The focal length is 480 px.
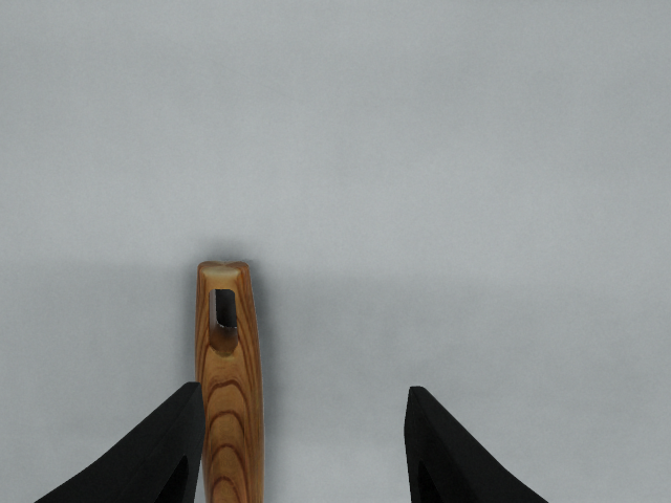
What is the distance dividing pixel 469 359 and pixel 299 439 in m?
0.074

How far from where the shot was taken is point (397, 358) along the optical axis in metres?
0.173

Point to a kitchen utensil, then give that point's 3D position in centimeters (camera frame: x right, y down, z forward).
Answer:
(228, 463), at (-3.8, 7.5, 16.5)

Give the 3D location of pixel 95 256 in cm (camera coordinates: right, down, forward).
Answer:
(-7.8, 0.2, 15.1)

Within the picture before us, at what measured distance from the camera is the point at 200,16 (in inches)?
4.83

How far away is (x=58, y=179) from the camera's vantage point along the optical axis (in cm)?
14.0

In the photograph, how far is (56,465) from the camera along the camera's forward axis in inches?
7.54

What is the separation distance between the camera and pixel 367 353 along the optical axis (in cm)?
17.2

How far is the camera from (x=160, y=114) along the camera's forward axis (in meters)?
0.133

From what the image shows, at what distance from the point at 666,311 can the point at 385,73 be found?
0.413 ft

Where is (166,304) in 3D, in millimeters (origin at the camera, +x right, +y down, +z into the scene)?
(-58, 18, 160)

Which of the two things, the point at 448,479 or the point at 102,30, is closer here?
the point at 448,479

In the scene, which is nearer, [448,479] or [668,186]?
[448,479]

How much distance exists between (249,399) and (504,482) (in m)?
0.107

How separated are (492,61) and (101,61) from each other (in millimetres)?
106

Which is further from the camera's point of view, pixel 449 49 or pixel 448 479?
pixel 449 49

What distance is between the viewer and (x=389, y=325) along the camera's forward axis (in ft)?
0.547

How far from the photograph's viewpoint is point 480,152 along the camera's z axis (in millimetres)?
141
